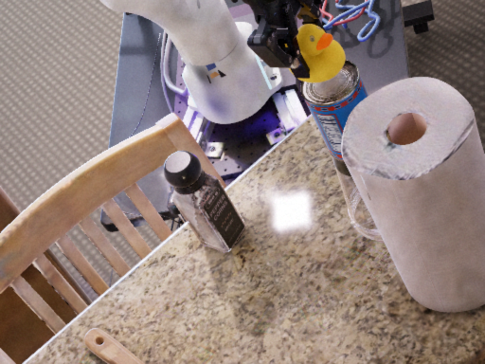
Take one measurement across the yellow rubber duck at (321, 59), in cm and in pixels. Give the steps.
Actual size ~ 6.4 cm
Opposite edges: (320, 27), (322, 81)
Size in the image = sqrt((322 - 320)**2 + (81 - 27)**2) = 54 px
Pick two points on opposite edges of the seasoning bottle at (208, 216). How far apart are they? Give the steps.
Actual size ~ 7.1 cm
Opposite edges: (190, 227), (232, 202)
Size in the image = sqrt((232 - 190)**2 + (227 - 202)**2) = 49 px
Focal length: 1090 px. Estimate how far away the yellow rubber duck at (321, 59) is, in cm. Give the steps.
Depth = focal length * actual size / size in the image = 1090 * 6.4 / 54 = 129.2 cm
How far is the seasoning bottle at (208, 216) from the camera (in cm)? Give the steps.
Depth = focal length * actual size / size in the image = 1090 * 7.1 / 49 = 157.9 cm
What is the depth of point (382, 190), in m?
1.204
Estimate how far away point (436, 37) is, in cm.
304.4
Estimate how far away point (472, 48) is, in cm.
296.8
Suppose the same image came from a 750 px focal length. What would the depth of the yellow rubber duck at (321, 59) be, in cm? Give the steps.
Depth = focal length * actual size / size in the image = 750 * 6.4 / 54 = 88.9 cm
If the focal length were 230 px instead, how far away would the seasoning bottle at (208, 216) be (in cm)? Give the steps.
Depth = focal length * actual size / size in the image = 230 * 7.1 / 49 = 33.3 cm
